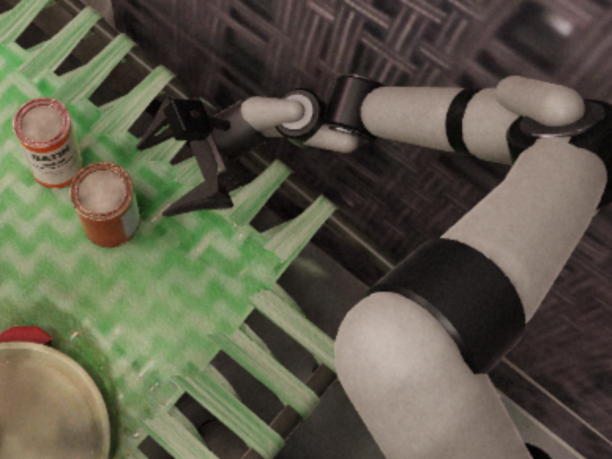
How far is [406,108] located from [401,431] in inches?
15.92

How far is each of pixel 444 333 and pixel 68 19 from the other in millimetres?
1317

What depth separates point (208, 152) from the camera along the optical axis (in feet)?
3.186

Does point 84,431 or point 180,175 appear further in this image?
point 180,175

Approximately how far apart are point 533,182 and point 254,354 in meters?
0.509

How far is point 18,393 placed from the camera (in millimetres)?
992

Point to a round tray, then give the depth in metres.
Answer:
[29, 407], 0.989 metres

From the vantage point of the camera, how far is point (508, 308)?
1.839 feet

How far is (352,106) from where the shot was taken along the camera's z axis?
3.031ft

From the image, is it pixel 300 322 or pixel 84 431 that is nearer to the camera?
pixel 84 431

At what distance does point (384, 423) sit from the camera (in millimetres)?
544

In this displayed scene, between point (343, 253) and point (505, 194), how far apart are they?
0.989m

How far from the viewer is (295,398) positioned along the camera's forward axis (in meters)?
1.036

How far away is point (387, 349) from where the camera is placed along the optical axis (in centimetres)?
52.6

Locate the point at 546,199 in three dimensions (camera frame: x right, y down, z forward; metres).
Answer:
(0.165, -0.022, 0.624)

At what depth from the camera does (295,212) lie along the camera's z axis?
63.66 inches

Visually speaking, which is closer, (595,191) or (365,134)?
(595,191)

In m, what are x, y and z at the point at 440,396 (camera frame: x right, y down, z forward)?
(0.078, 0.097, 0.531)
